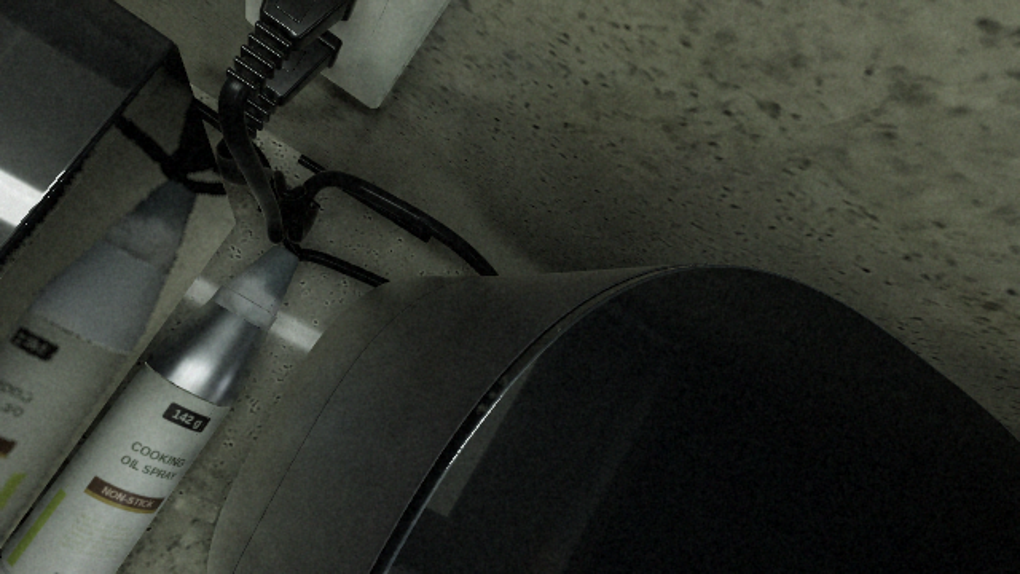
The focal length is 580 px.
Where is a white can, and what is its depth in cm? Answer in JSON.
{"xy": [102, 506], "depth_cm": 29.7}
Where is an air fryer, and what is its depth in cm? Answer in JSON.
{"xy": [225, 541], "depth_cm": 27.9}
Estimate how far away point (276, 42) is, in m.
0.17
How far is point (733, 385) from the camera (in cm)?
14.2
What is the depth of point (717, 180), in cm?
18.8
